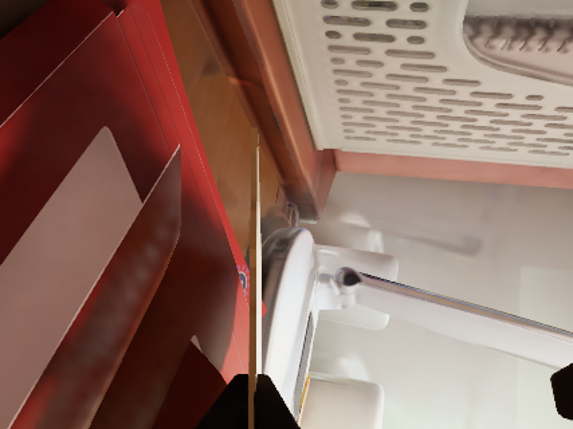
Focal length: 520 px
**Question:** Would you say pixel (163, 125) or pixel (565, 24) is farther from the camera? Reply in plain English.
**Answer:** Between pixel (565, 24) and pixel (163, 125), the one that lies farther from the camera is pixel (565, 24).

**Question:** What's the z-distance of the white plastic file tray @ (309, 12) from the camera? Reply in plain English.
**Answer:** By my estimate, the white plastic file tray @ (309, 12) is 10.2 inches from the camera.

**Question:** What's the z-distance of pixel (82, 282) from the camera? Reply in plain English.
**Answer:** In this image, the depth of pixel (82, 282) is roughly 6.0 inches.

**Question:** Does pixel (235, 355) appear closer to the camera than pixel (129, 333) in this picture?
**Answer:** no

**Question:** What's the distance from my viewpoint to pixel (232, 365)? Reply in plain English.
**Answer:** The photo places pixel (232, 365) at a depth of 9.6 inches.

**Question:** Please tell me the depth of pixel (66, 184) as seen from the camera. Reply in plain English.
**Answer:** Measured from the camera, pixel (66, 184) is 5.5 inches away.

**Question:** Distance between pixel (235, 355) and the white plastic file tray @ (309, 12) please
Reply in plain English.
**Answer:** The distance of pixel (235, 355) from the white plastic file tray @ (309, 12) is about 6.7 inches.

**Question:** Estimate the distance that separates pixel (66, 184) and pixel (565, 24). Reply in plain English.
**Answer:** Measured point to point, pixel (66, 184) and pixel (565, 24) are 9.3 inches apart.

